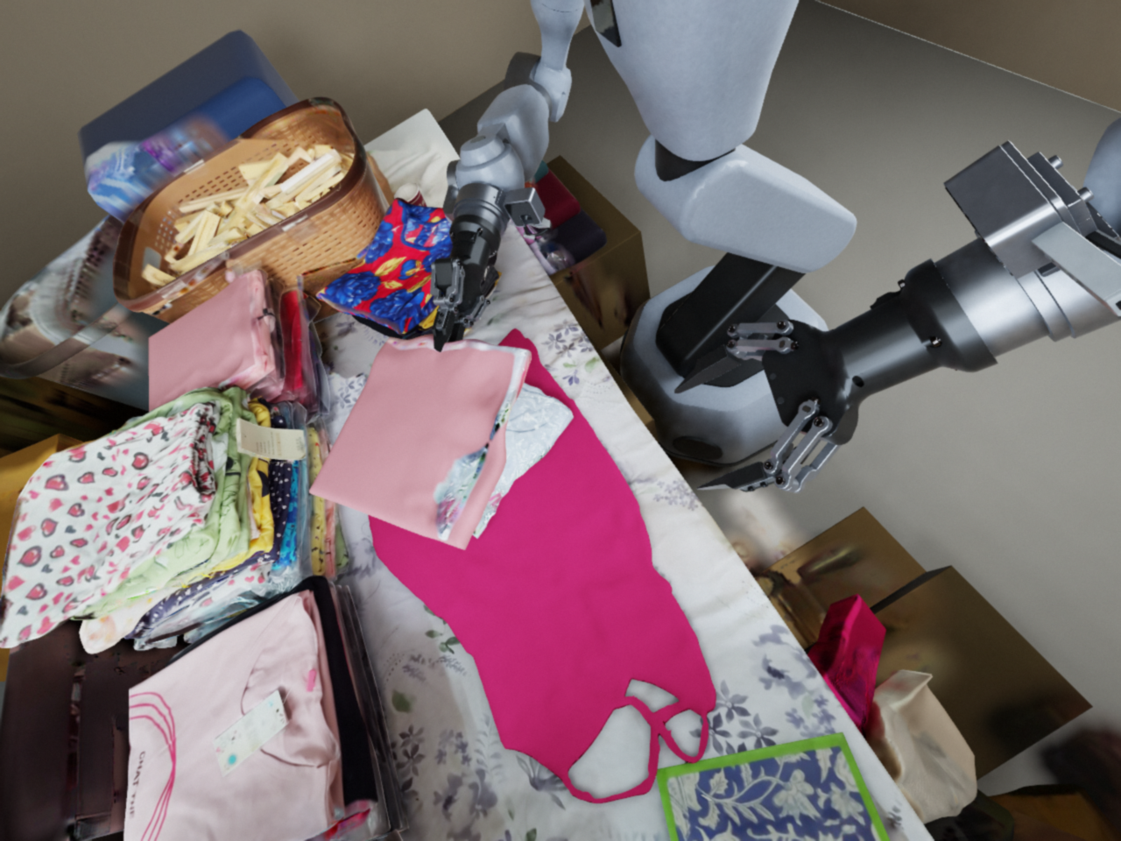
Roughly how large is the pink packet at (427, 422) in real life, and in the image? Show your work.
True size ≈ 21.8 cm
Endpoints: (390, 522), (459, 340)
Size in pixels = √((459 − 390)² + (522 − 340)²) = 195 px
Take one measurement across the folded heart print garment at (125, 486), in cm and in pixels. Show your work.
True size ≈ 31.4 cm
Endpoints: (2, 571), (208, 431)
Size in pixels = √((208 − 2)² + (571 − 431)²) = 249 px
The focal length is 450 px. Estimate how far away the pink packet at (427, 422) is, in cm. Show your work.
Depth = focal length × true size ÷ size in pixels = 450 × 21.8 ÷ 195 = 50.3 cm
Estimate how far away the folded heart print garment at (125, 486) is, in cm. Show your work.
Depth = focal length × true size ÷ size in pixels = 450 × 31.4 ÷ 249 = 56.7 cm
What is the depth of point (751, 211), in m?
0.759
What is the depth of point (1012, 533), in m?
1.084
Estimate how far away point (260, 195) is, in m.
1.029
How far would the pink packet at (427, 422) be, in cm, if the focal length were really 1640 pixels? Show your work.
Depth = focal length × true size ÷ size in pixels = 1640 × 21.8 ÷ 195 = 183.3 cm
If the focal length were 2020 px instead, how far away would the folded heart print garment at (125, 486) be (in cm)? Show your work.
Depth = focal length × true size ÷ size in pixels = 2020 × 31.4 ÷ 249 = 254.7 cm
